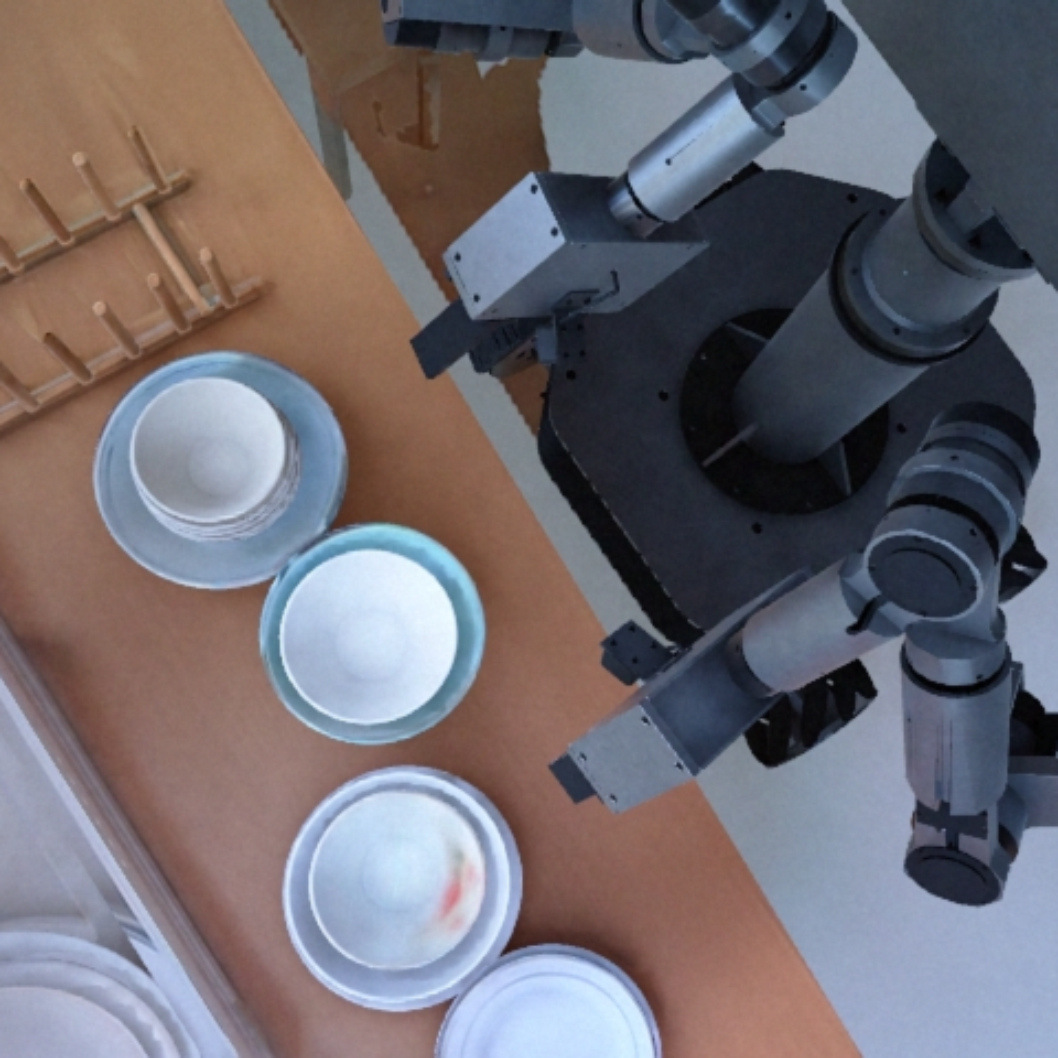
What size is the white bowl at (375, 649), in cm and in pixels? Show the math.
Physical size ≈ 11.7 cm
Opposite edges: (306, 699), (432, 574)
Size in the image = √((432 − 306)² + (699 − 574)²) = 177 px
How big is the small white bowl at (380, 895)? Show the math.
Physical size ≈ 11.4 cm
Opposite edges: (397, 789), (397, 969)
Size in the image = 969 − 789 = 180 px
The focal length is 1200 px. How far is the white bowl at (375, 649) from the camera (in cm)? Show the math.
Distance from the camera = focal length × physical size ÷ size in the image = 1200 × 11.7 ÷ 177 = 79.3 cm
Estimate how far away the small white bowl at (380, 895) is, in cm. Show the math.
Distance from the camera = focal length × physical size ÷ size in the image = 1200 × 11.4 ÷ 180 = 76.0 cm
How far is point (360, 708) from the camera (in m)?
0.818
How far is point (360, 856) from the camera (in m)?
0.822
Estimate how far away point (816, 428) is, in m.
1.244
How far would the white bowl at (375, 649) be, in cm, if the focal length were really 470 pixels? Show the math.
Distance from the camera = focal length × physical size ÷ size in the image = 470 × 11.7 ÷ 177 = 31.1 cm
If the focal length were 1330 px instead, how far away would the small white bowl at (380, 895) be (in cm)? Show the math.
Distance from the camera = focal length × physical size ÷ size in the image = 1330 × 11.4 ÷ 180 = 84.2 cm
